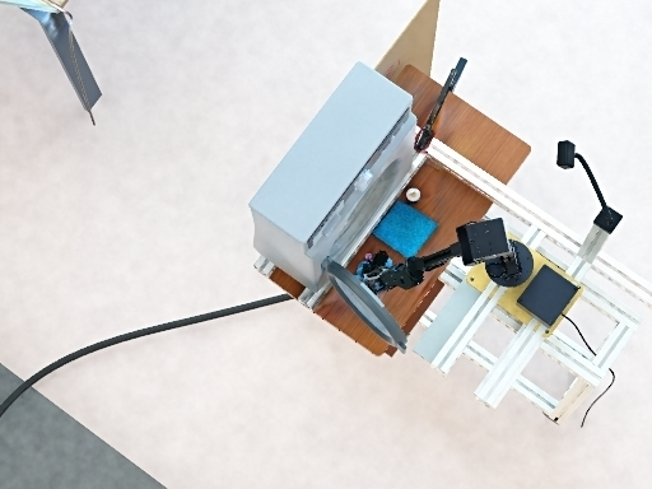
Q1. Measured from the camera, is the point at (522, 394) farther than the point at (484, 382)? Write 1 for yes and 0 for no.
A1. 1

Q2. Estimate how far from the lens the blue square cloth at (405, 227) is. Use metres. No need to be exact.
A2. 3.7 m

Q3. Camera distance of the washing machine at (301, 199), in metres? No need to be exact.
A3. 3.2 m

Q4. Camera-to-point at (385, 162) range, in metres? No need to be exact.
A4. 3.3 m

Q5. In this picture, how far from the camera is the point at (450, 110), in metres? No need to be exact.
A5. 3.7 m

